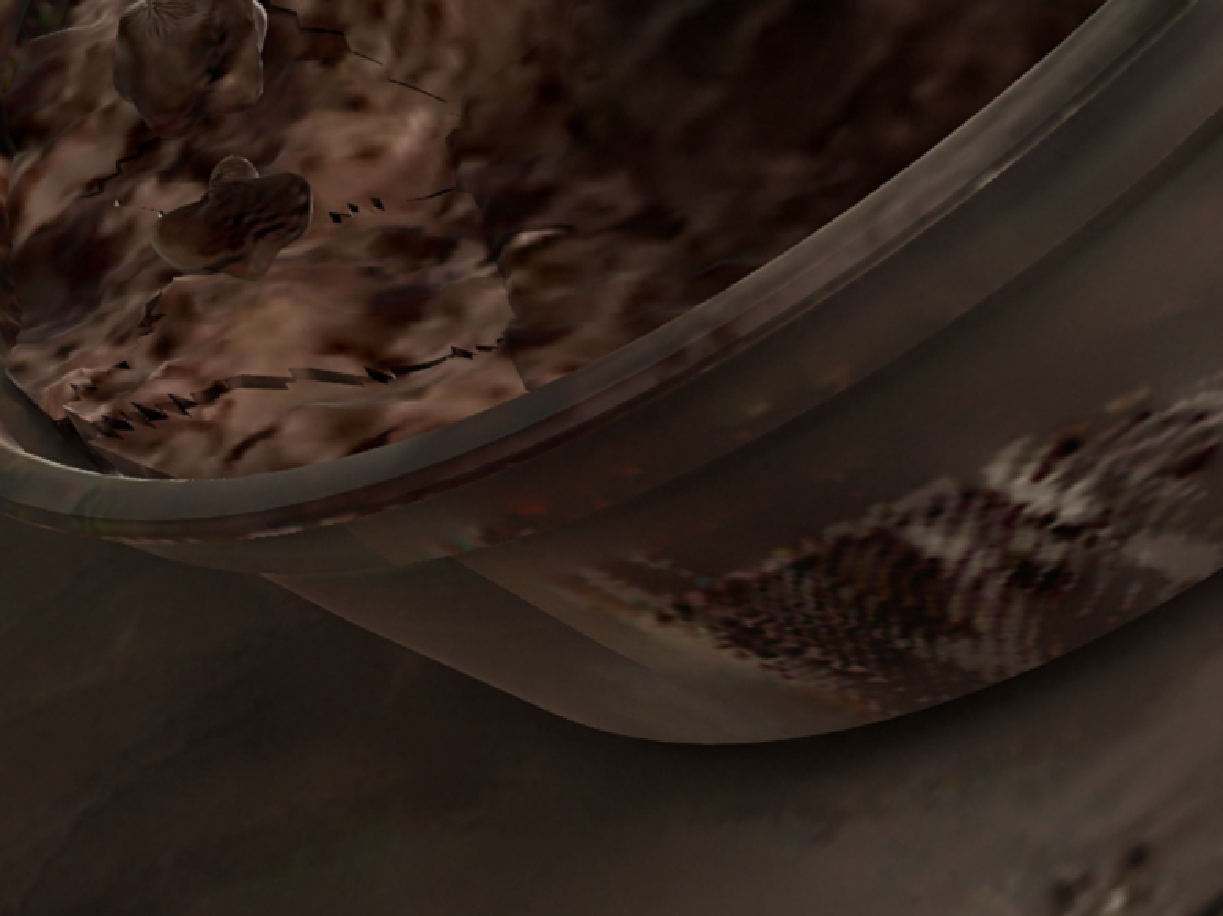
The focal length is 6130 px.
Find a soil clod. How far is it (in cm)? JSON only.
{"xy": [176, 51], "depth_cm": 48.7}
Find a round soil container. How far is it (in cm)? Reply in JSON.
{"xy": [775, 517], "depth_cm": 42.7}
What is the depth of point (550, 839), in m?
0.480
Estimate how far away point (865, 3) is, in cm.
48.0
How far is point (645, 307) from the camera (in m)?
0.464
